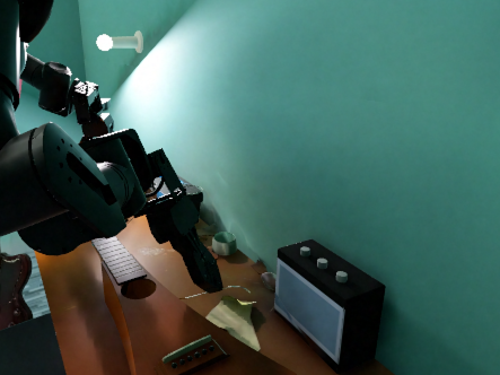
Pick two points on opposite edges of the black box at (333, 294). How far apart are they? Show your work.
Actual size ≈ 15.8 cm
Edges: (296, 333), (359, 268)
Size in the image = sqrt((359 - 296)^2 + (333 - 268)^2) = 91 px
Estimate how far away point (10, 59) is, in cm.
37.0
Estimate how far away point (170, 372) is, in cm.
48.7
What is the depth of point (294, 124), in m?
0.73
